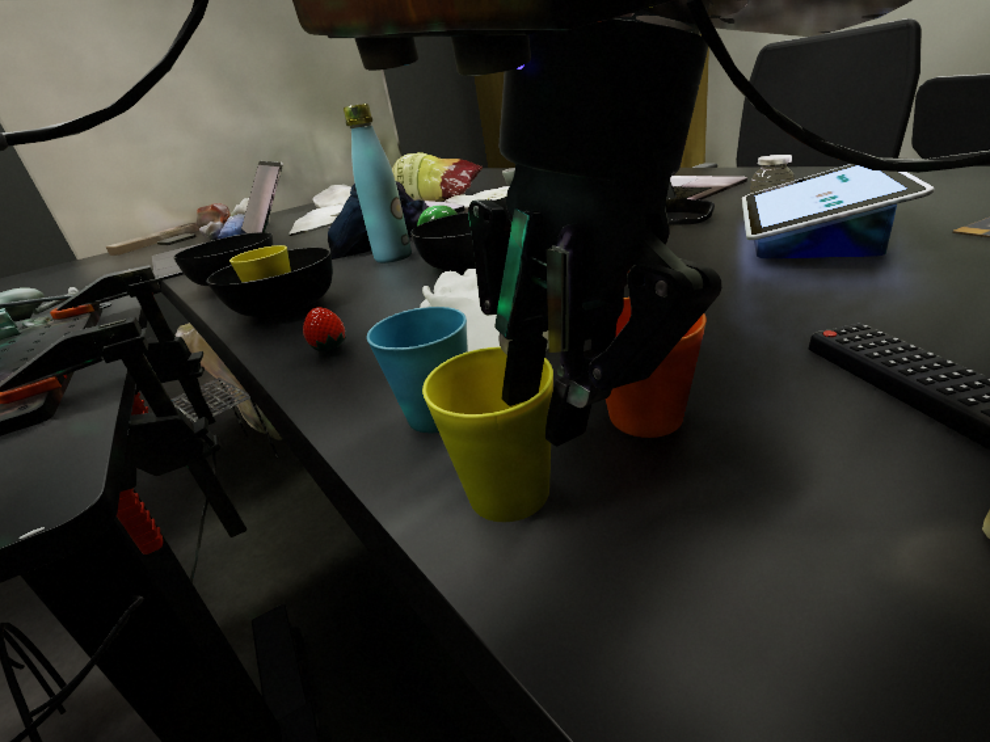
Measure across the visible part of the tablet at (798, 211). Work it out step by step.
Actual size ≈ 19.5 cm
Edge pixels: (743, 213), (896, 209)
Apparent size = √((896 − 743)² + (213 − 209)²) = 153 px
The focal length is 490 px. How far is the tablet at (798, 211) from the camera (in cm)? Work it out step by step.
Distance = focal length × actual size / apparent size = 490 × 19.5 / 153 = 62.5 cm
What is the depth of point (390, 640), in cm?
104.2
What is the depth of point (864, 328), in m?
0.427
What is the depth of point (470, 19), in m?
0.102
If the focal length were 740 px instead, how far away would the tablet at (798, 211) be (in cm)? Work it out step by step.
Distance = focal length × actual size / apparent size = 740 × 19.5 / 153 = 94.3 cm
